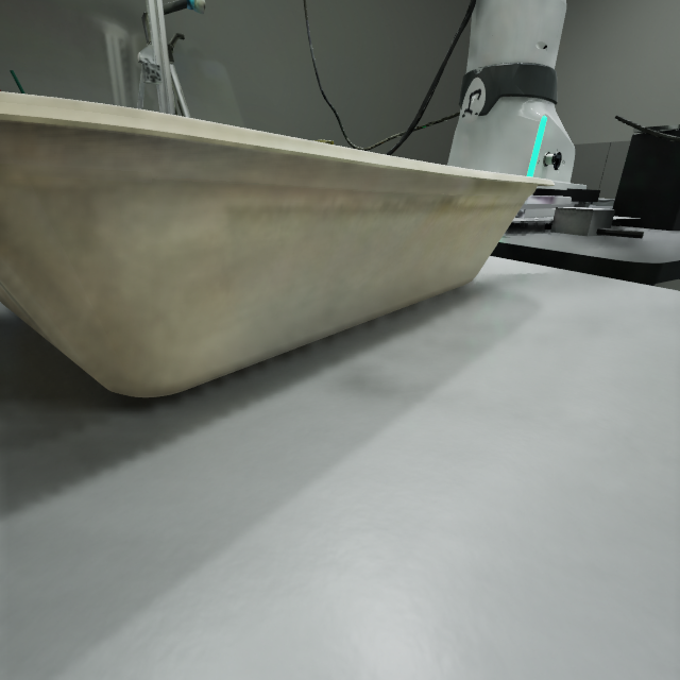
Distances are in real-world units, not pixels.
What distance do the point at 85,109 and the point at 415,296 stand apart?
122 mm

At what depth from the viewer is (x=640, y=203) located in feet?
1.835

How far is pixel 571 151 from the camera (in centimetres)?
56.4

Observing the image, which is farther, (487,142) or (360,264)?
(487,142)

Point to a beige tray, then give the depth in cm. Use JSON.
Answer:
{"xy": [190, 205], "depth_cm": 5.7}

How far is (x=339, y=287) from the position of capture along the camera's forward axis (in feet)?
0.333

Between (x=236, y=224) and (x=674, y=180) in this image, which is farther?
(x=674, y=180)

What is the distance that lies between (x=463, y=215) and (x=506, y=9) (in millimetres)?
506

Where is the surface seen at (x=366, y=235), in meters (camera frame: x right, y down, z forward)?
(0.006, -0.025, 0.095)

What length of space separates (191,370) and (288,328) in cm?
2.6

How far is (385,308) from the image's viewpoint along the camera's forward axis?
0.133 meters

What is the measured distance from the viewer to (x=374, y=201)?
0.291 feet

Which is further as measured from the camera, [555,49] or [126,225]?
[555,49]

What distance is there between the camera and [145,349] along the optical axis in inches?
2.70

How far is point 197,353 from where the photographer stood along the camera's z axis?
7.7cm

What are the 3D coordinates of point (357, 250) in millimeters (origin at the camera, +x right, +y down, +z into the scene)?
(4, -22, 96)

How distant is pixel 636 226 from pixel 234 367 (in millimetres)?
680

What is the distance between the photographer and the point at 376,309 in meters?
0.128
